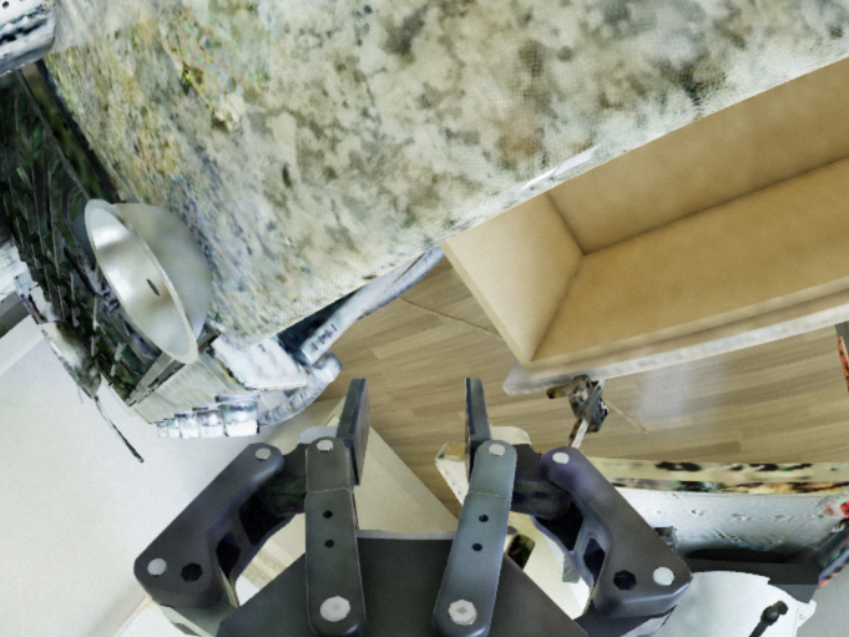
(1) which direction should the robot hand go, and how much, to face the stove grate located at <69, 150> straight on
(Unit: cm) A rough figure will do.
Solution: 31cm to the left, then 11cm up
(2) which direction should the robot hand go, and how much, to face the empty silver metal bowl located at <173, 264> straight on
(Unit: cm) A rough figure will do.
Solution: 15cm to the left, then 2cm up
(3) which direction should the robot hand go, and how much, to face the silver utensil canister located at <18, 35> straight on
(Unit: cm) A rough figure will do.
Solution: 31cm to the left, then 21cm up
(4) which direction should the robot hand go, and how much, to face point <461, 211> straight on
(Unit: cm) A rough figure will do.
Solution: 2cm to the right, then 7cm up
(5) which direction should the robot hand go, and how much, to face point <500, 89> straight on
(Unit: cm) A rough figure will do.
Solution: 3cm to the right, then 11cm up
(6) Work out how far left or right point <784, 335> is from the claw. (Unit: cm) A rough figure will do.
Solution: 29cm to the right
